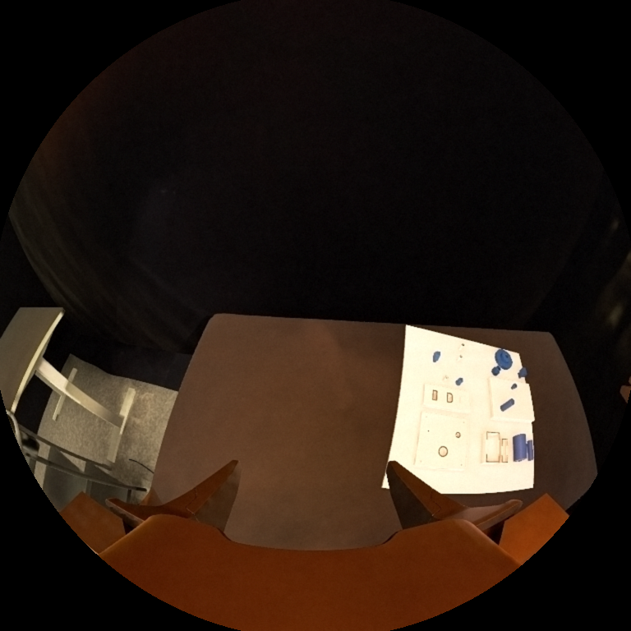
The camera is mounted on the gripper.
**Question:** Compute the norm of the vector from point <135, 229> to point <338, 66>. (Unit: mm)
**Answer:** 1002 mm

**Question:** Of point <204, 432> and point <135, 229>, is the latter farther from the camera? (Y/N)
**Answer:** Y

**Question:** Under 310 mm from the camera, point <504, 255>? (Y/N)
**Answer:** N

**Question:** Which is further into the scene, point <338, 66> or point <181, 338>?
**Answer:** point <181, 338>

**Question:** Give the depth of point <493, 309> relative to the camera. (Unit: mm)
**Answer:** 947 mm

**Question:** Give me the depth of point <418, 451>. (Unit: mm)
**Answer:** 319 mm

**Question:** Estimate the real-world distance between point <181, 338> and point <418, 451>. (Unit: mm)
**Answer:** 1470 mm

